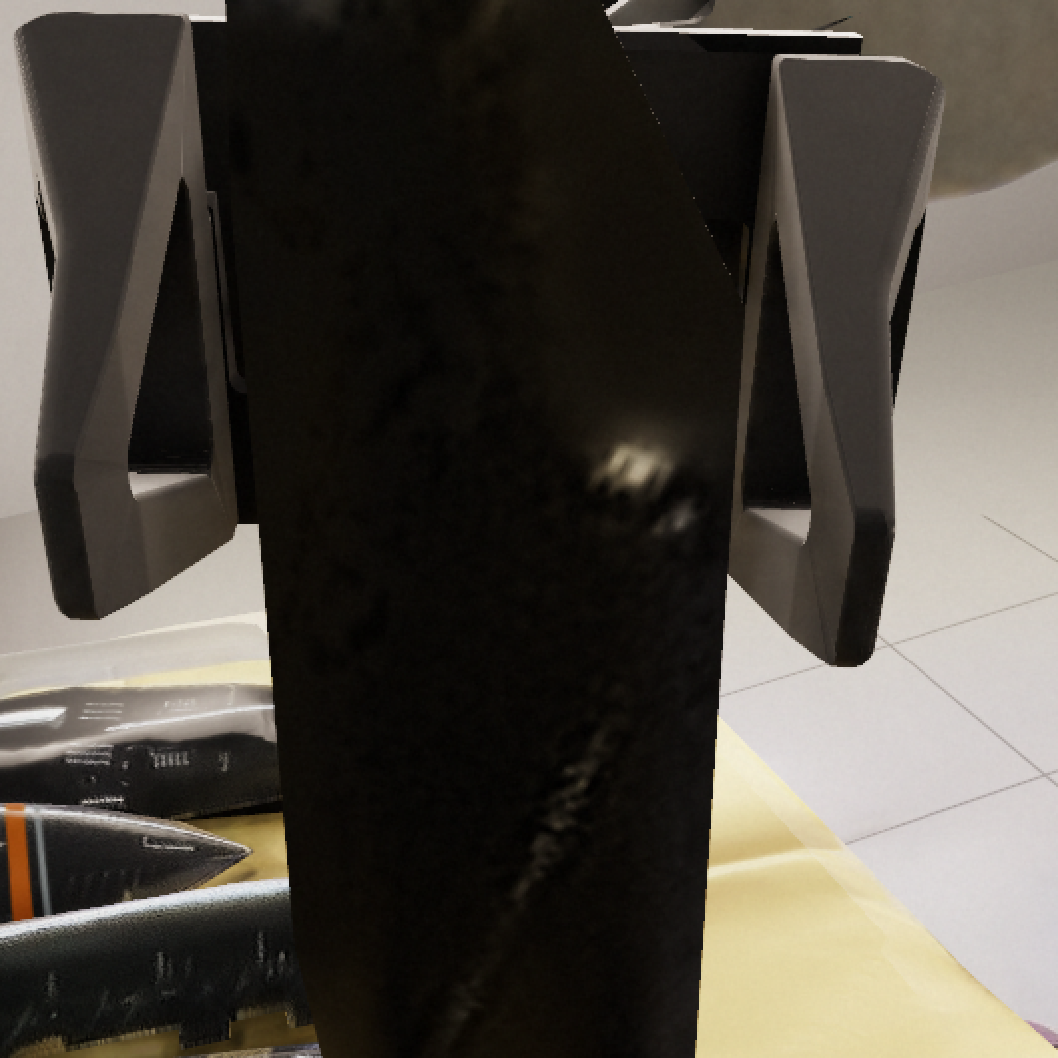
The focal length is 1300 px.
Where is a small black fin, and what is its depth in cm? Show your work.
Location: (437, 451)
Edge pixels: (265, 603), (728, 564)
Span in pixels = sqrt((728 - 265)**2 + (603 - 564)**2) = 465 px
Actual span ~ 2.8 cm
Depth = focal length * actual span / span in pixels = 1300 * 2.8 / 465 = 7.8 cm
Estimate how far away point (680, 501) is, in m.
0.074
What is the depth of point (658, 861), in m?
0.087
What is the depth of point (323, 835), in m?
0.086
